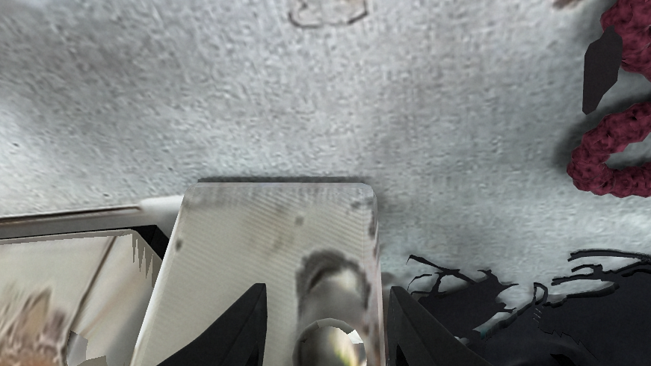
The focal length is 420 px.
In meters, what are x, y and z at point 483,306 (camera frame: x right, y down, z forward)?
(0.092, 0.072, 0.244)

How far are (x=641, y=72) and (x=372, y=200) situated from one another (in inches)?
3.53

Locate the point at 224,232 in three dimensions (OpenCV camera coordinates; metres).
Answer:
(-0.035, 0.017, 0.149)

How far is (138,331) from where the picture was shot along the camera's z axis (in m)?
0.176

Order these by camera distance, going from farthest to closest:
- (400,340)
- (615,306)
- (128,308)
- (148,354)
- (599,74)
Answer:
(615,306)
(128,308)
(148,354)
(400,340)
(599,74)

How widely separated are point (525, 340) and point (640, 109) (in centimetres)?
19.4

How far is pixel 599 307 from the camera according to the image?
0.761ft

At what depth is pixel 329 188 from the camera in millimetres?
159

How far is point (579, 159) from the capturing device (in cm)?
13.7

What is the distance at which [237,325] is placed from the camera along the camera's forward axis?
0.275 feet

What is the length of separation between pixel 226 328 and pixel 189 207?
0.271 ft

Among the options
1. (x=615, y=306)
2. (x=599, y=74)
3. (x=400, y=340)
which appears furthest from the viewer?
(x=615, y=306)

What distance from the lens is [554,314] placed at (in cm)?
24.7

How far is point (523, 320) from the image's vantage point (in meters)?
0.253

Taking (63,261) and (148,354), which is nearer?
(148,354)

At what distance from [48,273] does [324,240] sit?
10.5 centimetres

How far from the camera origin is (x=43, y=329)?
0.145 metres

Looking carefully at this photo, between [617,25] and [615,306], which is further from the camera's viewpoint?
[615,306]

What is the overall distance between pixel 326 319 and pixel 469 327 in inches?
7.01

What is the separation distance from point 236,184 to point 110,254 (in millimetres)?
54

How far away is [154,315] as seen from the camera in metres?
0.131

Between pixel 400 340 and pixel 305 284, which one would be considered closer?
pixel 400 340

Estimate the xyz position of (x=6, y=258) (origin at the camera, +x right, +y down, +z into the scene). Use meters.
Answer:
(-0.127, 0.030, 0.173)
